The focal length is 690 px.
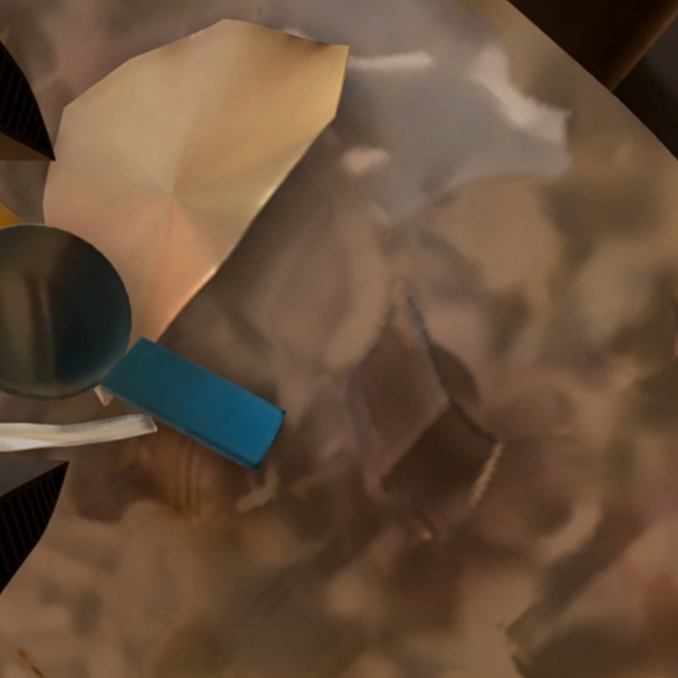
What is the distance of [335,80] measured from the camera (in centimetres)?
18.9

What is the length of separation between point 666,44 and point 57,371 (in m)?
0.623

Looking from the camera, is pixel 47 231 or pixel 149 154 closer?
pixel 47 231

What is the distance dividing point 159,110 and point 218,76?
19mm

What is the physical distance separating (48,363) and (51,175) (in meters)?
0.055

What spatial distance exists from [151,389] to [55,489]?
0.036m

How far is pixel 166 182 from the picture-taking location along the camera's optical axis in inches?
7.85

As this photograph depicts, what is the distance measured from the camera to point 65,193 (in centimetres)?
20.1

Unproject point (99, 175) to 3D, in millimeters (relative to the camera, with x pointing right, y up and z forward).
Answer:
(-69, 47, 202)

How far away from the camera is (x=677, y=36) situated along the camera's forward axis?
0.629m

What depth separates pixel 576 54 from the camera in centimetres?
38.9

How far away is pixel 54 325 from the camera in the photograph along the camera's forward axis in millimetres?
195

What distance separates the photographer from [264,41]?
0.635ft

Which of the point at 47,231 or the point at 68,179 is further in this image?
the point at 68,179

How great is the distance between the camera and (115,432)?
0.644ft

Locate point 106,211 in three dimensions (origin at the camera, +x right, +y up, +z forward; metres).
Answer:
(-0.067, 0.036, 0.201)
